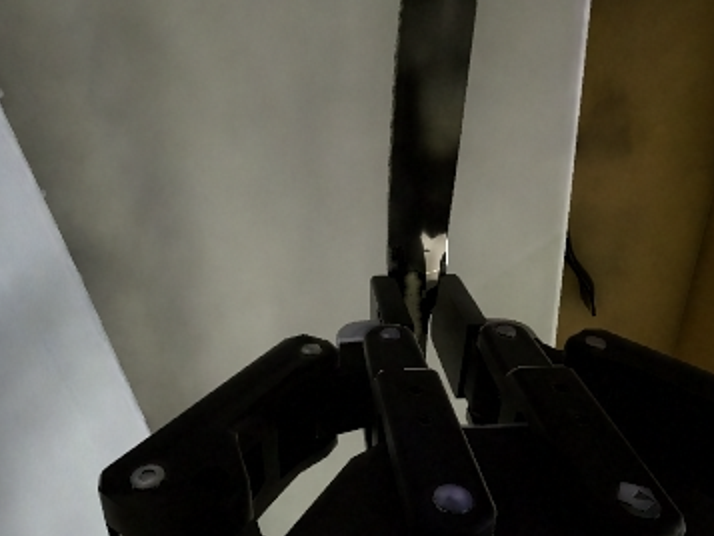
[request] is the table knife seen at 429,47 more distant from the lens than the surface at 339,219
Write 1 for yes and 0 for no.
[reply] 0
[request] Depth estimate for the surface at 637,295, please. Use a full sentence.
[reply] The z-distance from the camera to the surface at 637,295 is 0.432 meters.
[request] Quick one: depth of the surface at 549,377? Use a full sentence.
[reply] As far as I can tell, the surface at 549,377 is 0.103 meters from the camera.
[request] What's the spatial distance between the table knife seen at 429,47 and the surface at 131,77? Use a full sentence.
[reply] distance from the table knife seen at 429,47 to the surface at 131,77 is roughly 0.108 meters
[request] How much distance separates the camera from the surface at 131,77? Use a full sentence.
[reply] The depth of the surface at 131,77 is 0.197 meters.
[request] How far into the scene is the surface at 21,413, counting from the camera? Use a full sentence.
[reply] The distance between the lens and the surface at 21,413 is 0.145 meters.
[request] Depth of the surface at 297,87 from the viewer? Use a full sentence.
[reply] The surface at 297,87 sits 0.201 meters from the camera.
